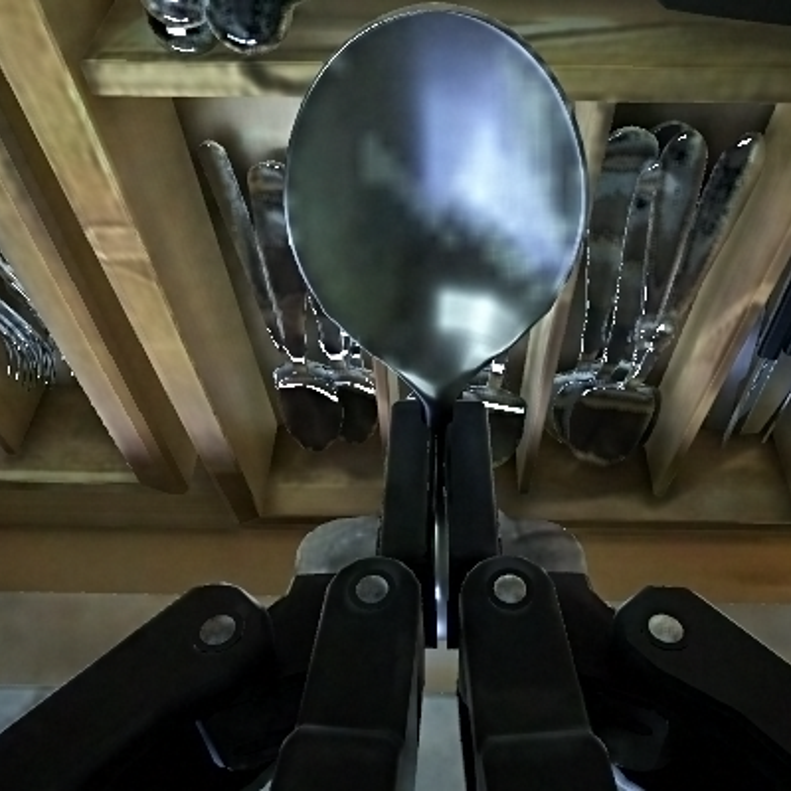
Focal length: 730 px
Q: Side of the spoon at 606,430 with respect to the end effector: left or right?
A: right
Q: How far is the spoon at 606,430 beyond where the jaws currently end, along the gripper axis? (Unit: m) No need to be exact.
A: 0.18 m
